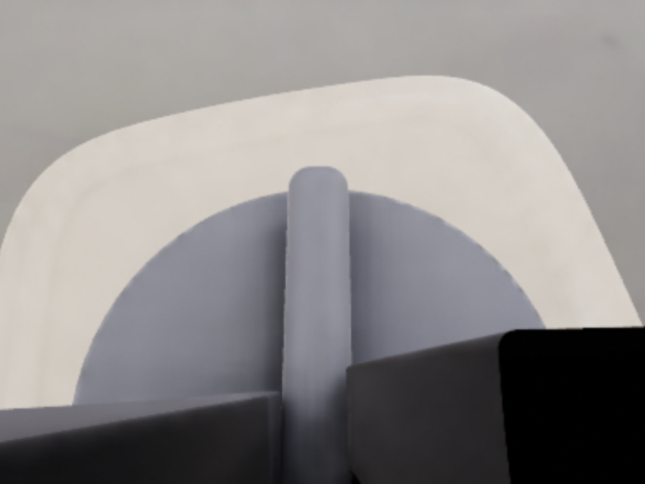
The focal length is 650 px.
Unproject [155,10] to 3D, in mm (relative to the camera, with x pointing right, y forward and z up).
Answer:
(-112, 435, 154)

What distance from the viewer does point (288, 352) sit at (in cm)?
7.5

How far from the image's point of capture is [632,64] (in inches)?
17.08

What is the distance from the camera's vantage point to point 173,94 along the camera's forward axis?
407 mm

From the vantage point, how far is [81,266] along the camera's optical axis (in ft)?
0.62

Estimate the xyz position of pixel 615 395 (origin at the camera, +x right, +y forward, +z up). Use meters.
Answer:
(0.015, 0.033, -0.008)

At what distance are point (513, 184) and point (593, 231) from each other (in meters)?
0.03

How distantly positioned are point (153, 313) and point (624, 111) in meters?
0.40

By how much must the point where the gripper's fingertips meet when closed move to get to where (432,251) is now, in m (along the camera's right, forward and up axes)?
(0.017, 0.017, 0.022)

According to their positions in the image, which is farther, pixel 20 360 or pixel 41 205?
pixel 41 205

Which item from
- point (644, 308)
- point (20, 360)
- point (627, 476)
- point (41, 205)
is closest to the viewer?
point (627, 476)

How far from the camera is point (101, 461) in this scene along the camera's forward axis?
0.86 inches

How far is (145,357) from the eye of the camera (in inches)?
3.48

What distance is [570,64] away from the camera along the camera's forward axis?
0.43m

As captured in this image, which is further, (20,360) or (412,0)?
(412,0)

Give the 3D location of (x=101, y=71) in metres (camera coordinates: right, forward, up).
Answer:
(-0.140, 0.412, 0.108)

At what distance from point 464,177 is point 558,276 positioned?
0.04 meters

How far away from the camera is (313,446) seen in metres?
0.07

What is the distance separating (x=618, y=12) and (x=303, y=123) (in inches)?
13.93

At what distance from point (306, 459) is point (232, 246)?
37 millimetres

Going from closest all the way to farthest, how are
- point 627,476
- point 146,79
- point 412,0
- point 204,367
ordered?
1. point 627,476
2. point 204,367
3. point 146,79
4. point 412,0

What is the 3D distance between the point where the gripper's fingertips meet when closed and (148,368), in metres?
0.03

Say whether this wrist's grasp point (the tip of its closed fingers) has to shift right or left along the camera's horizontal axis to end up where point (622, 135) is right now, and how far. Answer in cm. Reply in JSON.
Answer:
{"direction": "right", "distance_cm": 19.1}

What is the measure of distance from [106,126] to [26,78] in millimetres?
64

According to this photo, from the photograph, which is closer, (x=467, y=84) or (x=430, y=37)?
(x=467, y=84)

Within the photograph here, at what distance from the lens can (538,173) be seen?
7.36 inches

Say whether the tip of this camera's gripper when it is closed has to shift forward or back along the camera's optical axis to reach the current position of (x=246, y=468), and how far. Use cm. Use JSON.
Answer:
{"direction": "back", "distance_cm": 2.9}
